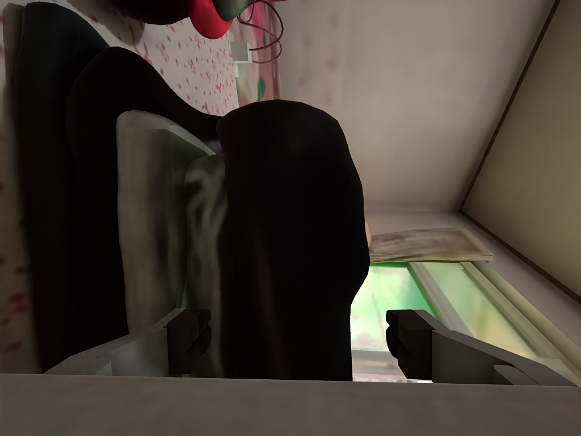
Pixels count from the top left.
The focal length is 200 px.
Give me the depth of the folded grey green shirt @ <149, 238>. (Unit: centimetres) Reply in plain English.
The camera is separated from the folded grey green shirt @ <149, 238> by 11.2 centimeters.
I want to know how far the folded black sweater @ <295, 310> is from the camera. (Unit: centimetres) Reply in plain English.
The camera's distance to the folded black sweater @ <295, 310> comes out to 8.8 centimeters.
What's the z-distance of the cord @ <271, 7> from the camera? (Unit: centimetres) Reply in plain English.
Relative to the camera, the cord @ <271, 7> sits at a depth of 51.4 centimeters.
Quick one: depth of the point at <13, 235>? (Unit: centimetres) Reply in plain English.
From where the picture was taken, the point at <13, 235> is about 10.4 centimeters away.
